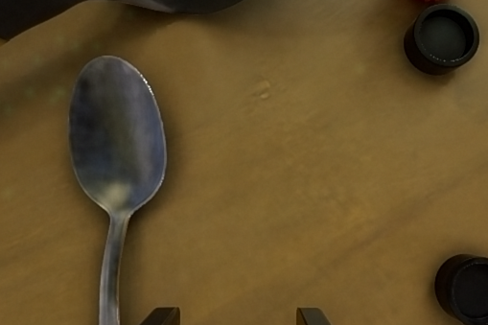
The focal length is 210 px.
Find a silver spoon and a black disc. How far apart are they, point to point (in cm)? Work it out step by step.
Silver spoon: pixel (126, 159), depth ≈ 9.8 cm
Black disc: pixel (445, 41), depth ≈ 10.3 cm
Offset across the image ≈ 16.2 cm
Depth offset = 10.3 - 9.8 = 0.5 cm
Distance = √(offset across the image² + depth offset²) = √(16.2² + 0.5²) = 16.2 cm
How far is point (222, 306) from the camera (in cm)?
9.7
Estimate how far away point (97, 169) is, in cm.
9.5
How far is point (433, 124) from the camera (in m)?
0.105
